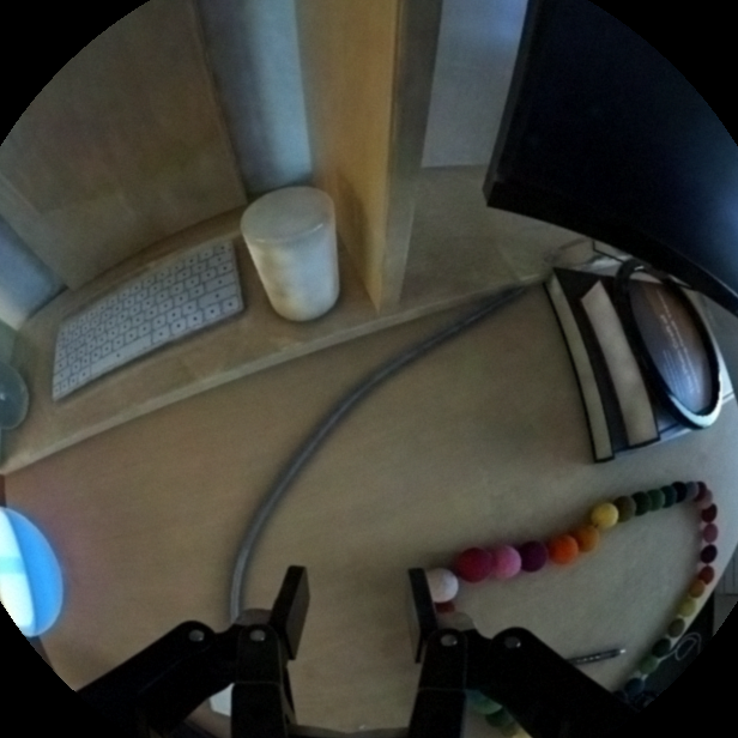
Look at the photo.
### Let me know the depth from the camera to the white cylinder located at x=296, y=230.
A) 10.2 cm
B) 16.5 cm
B

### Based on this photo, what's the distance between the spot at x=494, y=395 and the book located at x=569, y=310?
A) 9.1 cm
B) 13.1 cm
B

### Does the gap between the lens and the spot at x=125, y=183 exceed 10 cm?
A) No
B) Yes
B

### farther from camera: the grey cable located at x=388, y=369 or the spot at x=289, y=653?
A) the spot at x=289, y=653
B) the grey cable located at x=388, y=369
B

